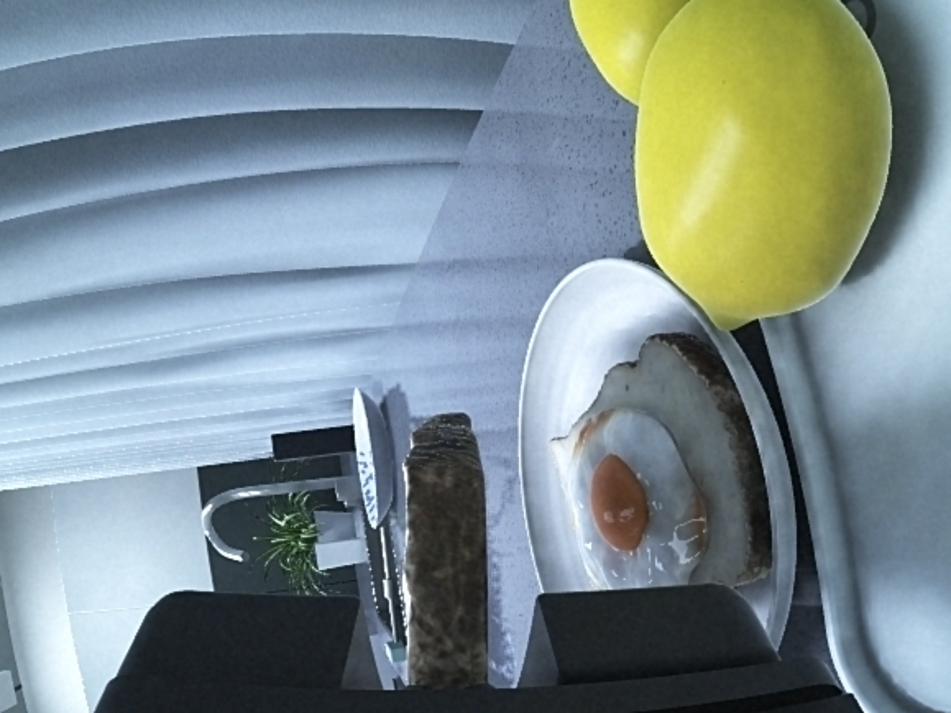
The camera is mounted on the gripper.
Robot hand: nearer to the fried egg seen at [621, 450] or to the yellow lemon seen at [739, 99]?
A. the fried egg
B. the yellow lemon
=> A
